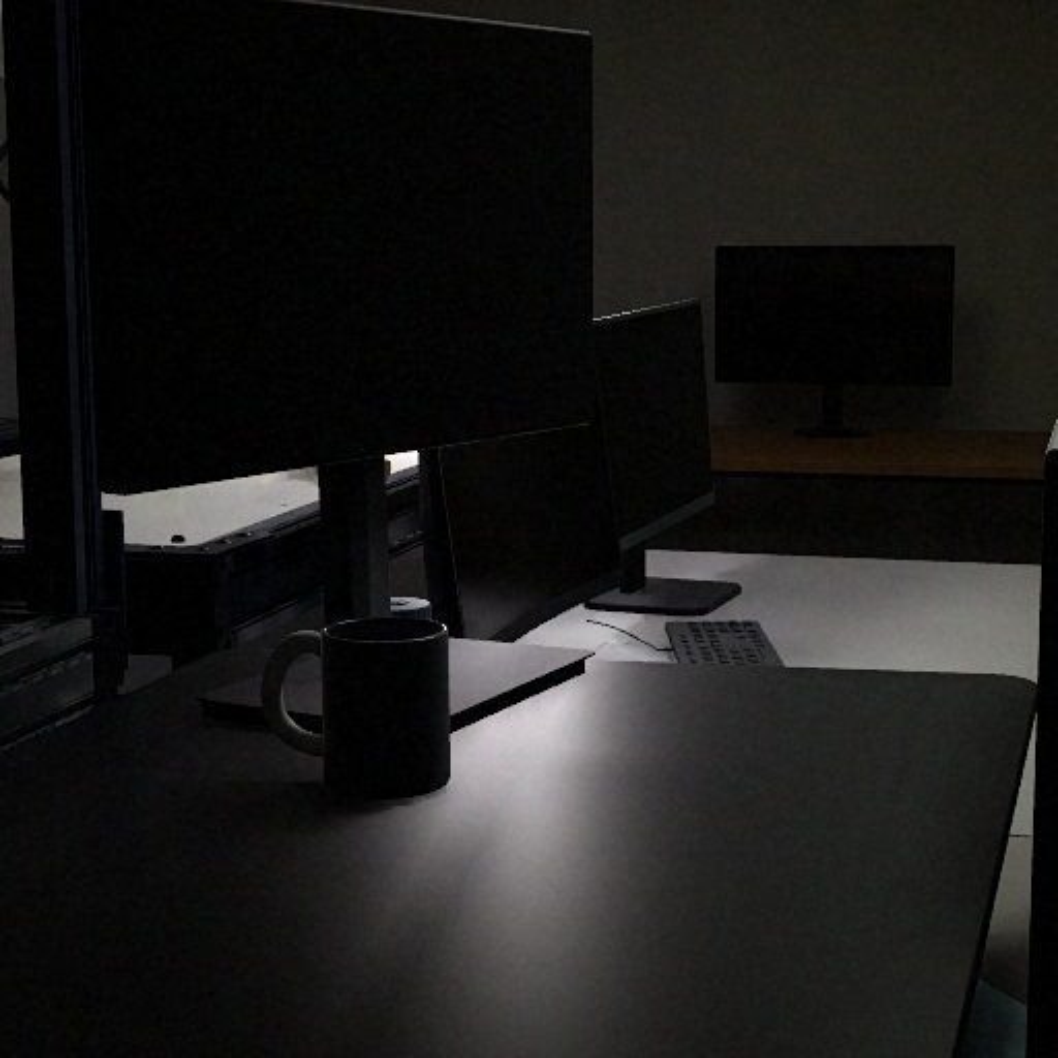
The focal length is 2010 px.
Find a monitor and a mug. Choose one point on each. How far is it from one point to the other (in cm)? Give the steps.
Monitor: pixel (310, 249), depth ≈ 142.6 cm
Mug: pixel (391, 757), depth ≈ 125.9 cm
Gap across the image ≈ 34.8 cm
Depth gap = 142.6 - 125.9 = 16.7 cm
Total distance = sqrt(gap across the image^2 + depth gap^2) = sqrt(34.8^2 + 16.7^2) = 38.6 cm
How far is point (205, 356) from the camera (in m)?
1.352
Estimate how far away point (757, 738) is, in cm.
140.8
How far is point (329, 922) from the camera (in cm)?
104.8
